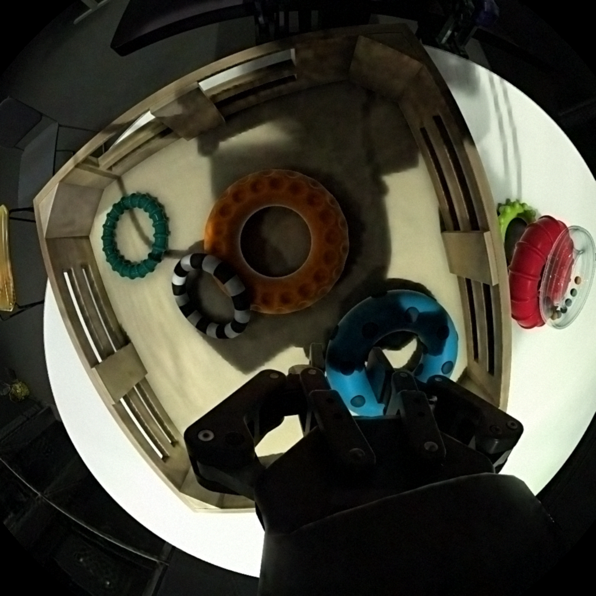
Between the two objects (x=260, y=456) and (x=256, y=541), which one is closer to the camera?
(x=260, y=456)

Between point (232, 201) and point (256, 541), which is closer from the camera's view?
point (232, 201)

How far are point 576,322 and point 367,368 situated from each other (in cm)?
28.1

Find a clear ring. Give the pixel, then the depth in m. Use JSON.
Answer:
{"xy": [570, 251], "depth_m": 0.097}

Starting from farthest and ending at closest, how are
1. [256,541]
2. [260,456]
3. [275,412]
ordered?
[256,541], [260,456], [275,412]

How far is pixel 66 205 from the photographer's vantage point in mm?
121

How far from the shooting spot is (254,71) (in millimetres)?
109

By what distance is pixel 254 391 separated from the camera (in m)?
0.101

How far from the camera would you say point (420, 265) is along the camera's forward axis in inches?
6.38

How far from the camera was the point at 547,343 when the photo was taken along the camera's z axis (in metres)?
0.176

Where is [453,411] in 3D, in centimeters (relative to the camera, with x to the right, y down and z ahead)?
(8.0, 5.9, 10.6)

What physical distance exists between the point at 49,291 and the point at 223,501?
271mm

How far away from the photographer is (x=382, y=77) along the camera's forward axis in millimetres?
115

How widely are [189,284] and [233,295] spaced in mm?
51

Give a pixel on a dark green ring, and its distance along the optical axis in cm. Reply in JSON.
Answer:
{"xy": [162, 241], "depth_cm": 15.4}

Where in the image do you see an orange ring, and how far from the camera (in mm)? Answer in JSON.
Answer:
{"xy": [246, 191], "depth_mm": 134}

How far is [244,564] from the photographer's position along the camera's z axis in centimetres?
29.5

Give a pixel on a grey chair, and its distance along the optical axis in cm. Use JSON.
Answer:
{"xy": [44, 160], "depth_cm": 70.8}

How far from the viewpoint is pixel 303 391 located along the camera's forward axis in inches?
4.35

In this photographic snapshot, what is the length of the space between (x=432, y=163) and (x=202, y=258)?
6.18 inches

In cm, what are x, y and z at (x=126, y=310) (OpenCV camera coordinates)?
(-14.0, 1.0, 17.6)
